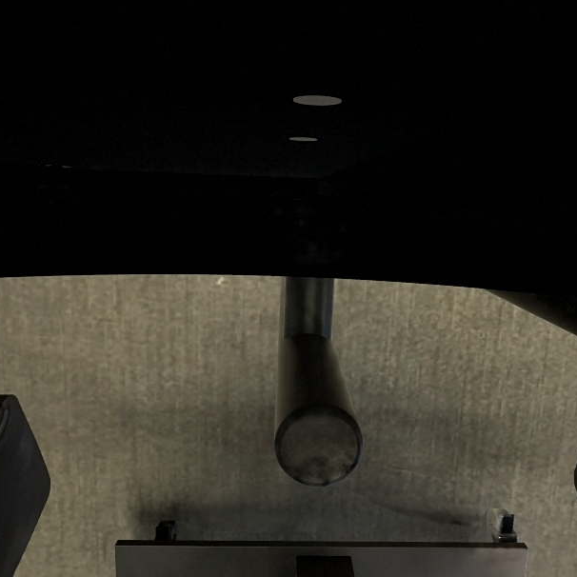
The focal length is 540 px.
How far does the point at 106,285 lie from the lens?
806 mm

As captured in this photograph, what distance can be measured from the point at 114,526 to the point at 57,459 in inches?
5.60

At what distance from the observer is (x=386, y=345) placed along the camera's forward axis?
827 mm

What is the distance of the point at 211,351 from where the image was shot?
0.826 metres

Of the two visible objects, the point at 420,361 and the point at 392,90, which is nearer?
the point at 392,90

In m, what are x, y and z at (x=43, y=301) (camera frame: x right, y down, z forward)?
(-0.364, 0.019, 0.810)

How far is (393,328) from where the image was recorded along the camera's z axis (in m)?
0.822

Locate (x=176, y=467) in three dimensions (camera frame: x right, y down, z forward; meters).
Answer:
(-0.176, 0.283, 0.859)

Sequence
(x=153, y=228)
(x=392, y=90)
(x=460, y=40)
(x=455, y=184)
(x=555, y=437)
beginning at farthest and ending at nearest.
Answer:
(x=555, y=437) > (x=455, y=184) > (x=392, y=90) > (x=460, y=40) > (x=153, y=228)

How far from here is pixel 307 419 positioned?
6.8 centimetres

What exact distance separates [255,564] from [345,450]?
83.4 centimetres

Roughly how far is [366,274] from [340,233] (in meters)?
0.019

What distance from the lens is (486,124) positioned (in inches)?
4.59

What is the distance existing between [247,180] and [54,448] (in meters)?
0.524

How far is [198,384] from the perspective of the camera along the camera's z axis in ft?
2.739

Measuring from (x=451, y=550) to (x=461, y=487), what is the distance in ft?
0.333

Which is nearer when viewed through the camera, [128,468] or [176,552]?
[176,552]

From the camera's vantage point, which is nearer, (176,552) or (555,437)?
(176,552)

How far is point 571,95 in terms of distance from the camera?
0.082 metres

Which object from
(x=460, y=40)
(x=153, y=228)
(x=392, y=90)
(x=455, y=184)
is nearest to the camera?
(x=153, y=228)

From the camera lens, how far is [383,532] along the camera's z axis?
883 mm

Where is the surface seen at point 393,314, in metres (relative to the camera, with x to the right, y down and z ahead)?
(0.159, 0.040, 0.818)

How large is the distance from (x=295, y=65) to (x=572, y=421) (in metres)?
0.929
